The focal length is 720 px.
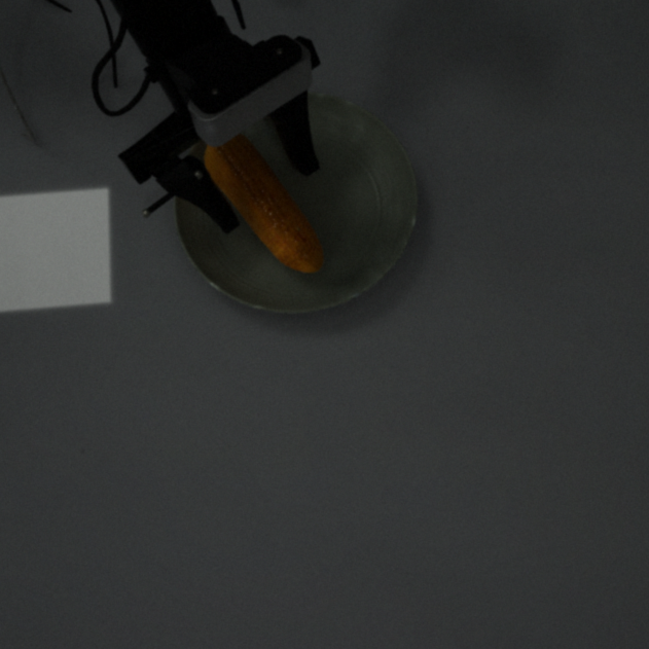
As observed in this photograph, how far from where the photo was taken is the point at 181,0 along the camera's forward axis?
0.44m

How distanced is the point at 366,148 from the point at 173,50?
0.20 meters

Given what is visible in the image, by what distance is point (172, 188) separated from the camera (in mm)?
504

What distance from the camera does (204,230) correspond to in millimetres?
582

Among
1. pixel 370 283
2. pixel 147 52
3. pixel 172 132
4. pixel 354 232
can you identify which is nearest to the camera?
pixel 147 52

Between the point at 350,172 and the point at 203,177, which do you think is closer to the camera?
the point at 203,177

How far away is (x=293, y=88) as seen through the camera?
0.44 m

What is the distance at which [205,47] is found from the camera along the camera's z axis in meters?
0.45

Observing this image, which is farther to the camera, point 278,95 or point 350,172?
point 350,172

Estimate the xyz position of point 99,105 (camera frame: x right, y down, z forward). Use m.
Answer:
(-0.155, -0.151, 0.497)

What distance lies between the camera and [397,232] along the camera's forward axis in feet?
1.89

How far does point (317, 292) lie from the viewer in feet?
1.88

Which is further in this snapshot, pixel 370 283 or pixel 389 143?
pixel 389 143

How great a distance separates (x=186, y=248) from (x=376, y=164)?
0.17 meters

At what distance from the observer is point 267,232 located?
0.55 m

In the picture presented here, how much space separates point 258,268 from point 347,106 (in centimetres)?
15.3

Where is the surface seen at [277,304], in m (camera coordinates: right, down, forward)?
(-0.037, -0.015, 0.557)

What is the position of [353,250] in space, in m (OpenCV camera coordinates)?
(0.023, -0.060, 0.584)

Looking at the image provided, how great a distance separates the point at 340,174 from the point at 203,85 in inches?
7.55

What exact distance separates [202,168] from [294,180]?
0.10m

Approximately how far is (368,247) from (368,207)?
0.115 ft

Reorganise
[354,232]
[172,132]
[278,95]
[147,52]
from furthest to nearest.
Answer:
1. [354,232]
2. [172,132]
3. [147,52]
4. [278,95]

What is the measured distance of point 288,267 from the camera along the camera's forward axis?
1.901 ft
